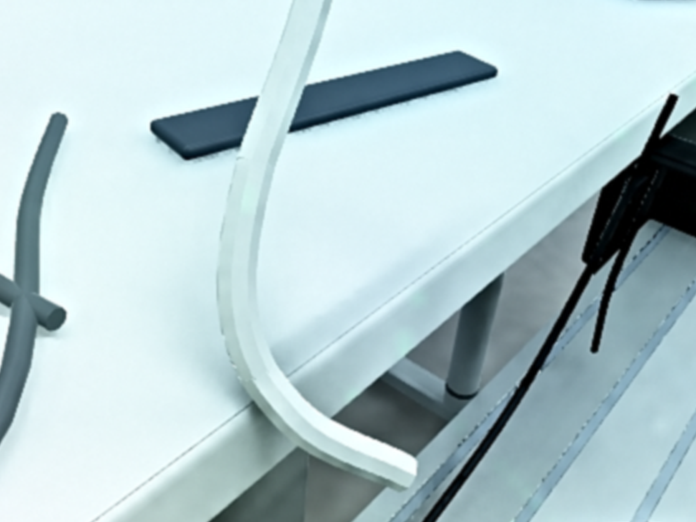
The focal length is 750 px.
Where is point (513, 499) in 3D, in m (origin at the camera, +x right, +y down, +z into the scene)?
(0.056, 0.080, 0.254)

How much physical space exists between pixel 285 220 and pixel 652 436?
0.170m

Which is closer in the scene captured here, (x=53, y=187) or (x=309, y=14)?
(x=309, y=14)

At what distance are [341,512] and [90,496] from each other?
104.7 cm

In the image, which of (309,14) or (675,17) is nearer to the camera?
(309,14)

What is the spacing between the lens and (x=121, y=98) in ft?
0.859

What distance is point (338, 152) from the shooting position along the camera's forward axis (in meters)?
0.241

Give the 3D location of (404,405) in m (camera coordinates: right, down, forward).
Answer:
(0.098, 0.249, 1.306)

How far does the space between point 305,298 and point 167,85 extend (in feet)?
0.431

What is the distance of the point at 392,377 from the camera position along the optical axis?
1.307 meters

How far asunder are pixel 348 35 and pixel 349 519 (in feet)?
3.014

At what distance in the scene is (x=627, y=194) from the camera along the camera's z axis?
0.239 metres

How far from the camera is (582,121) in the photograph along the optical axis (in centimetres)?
27.6

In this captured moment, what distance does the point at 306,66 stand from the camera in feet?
0.494

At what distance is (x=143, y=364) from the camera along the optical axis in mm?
158

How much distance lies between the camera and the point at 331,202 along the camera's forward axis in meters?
0.216

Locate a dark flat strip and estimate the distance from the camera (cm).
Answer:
[424,83], 28.1 cm

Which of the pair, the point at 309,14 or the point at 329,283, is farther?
the point at 329,283

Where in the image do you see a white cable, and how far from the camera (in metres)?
[311, 4], 0.150 metres

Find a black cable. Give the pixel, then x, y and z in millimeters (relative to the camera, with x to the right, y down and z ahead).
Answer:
(556, 334), at (67, 24, 242)
